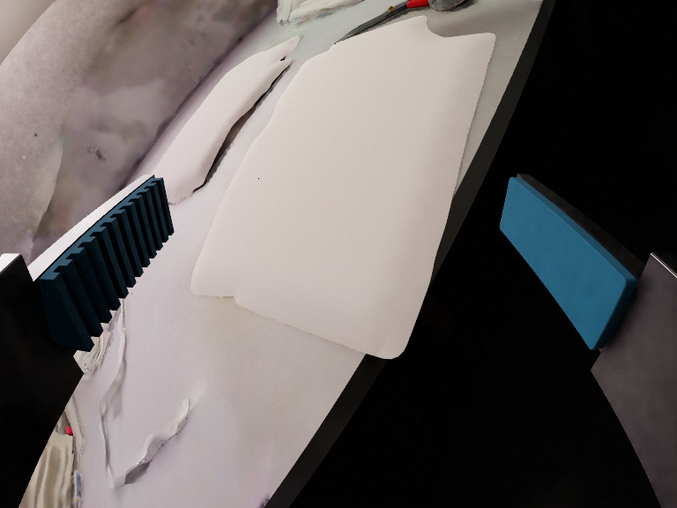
The long white strip @ x=150, y=448 appears at a camera distance of 0.333 m.
The white cloth @ x=189, y=154 appears at a camera distance of 0.668 m.
The spot at pixel x=585, y=43 appears at a camera distance of 1.135 m.
The spot at pixel x=267, y=242 appears at a camera distance of 0.375 m.
